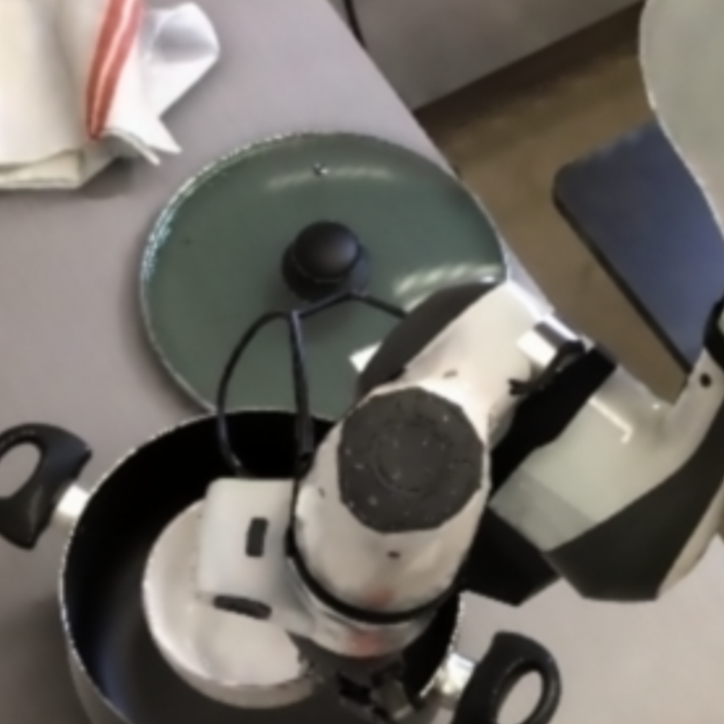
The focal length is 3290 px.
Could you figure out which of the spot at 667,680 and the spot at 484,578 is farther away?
the spot at 667,680
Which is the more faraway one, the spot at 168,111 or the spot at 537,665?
the spot at 168,111
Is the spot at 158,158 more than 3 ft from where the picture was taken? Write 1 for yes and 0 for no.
1
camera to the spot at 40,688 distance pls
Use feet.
6.8 ft
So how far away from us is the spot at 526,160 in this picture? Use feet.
11.1 ft
